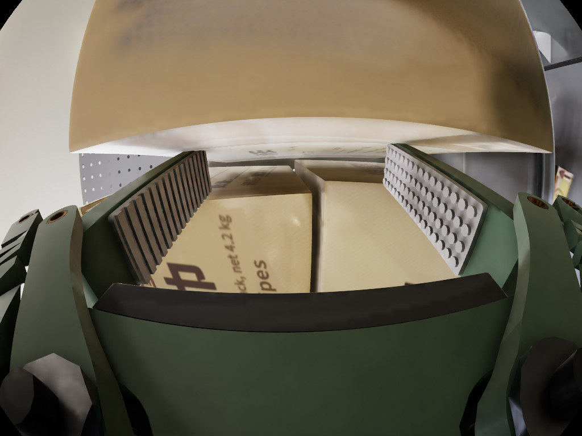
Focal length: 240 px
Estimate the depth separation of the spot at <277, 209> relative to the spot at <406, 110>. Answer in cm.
10.7 centimeters

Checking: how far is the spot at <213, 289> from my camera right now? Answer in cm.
17.8 centimeters

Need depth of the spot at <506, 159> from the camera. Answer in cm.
12.8 centimeters

